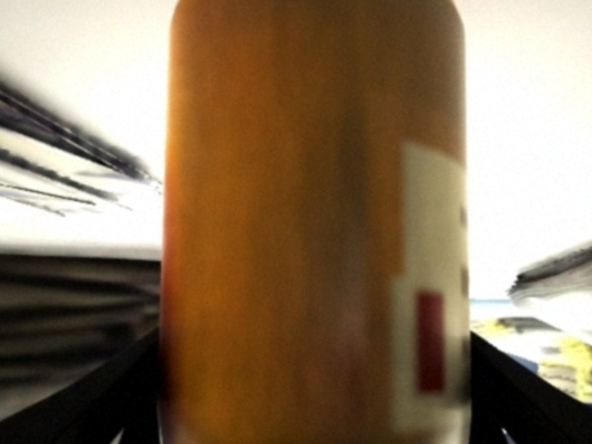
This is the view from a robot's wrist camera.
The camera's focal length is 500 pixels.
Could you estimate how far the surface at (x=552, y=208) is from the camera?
The camera depth at the surface at (x=552, y=208) is 0.416 meters.
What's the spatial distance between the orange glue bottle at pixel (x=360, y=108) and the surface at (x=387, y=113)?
The estimated distance from the surface at (x=387, y=113) to the orange glue bottle at pixel (x=360, y=108) is 0.005 meters.
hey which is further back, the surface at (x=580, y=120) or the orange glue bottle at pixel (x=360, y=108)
In this photo, of the surface at (x=580, y=120) and the orange glue bottle at pixel (x=360, y=108), the more distant one is the surface at (x=580, y=120).
